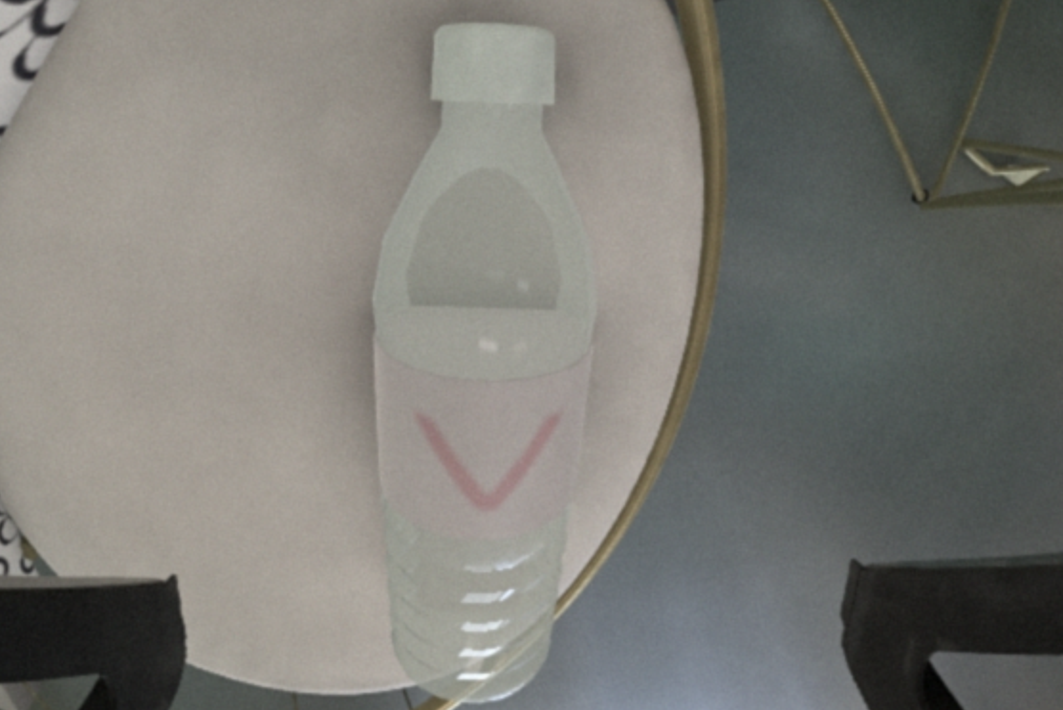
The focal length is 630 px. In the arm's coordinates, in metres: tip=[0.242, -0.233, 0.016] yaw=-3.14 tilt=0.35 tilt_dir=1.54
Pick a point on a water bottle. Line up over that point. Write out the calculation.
Water bottle: at (467, 477)
Spot straight below the gripper: (504, 360)
Error right in the image ~ -0.009 m
Error up in the image ~ -0.036 m
Image right, in the arm's axes = (cos(yaw), sin(yaw)) = (cos(-3.14), sin(-3.14)) = (-1.000, -0.002)
Image up, in the arm's axes = (-sin(yaw), cos(yaw)) = (0.002, -1.000)
Move = error right * image right + error up * image up = -0.009 * (-1.000, -0.002) + (-0.036) * (0.002, -1.000) = (0.009, 0.036) m
New position = tip + move = (0.242, -0.233) + (0.009, 0.036) = (0.251, -0.197) m
Length of the move = sqrt(0.009**2 + 0.036**2) = 0.037 m
Already lined up (within 0.02 m)? 0.037 >= 0.02, so no
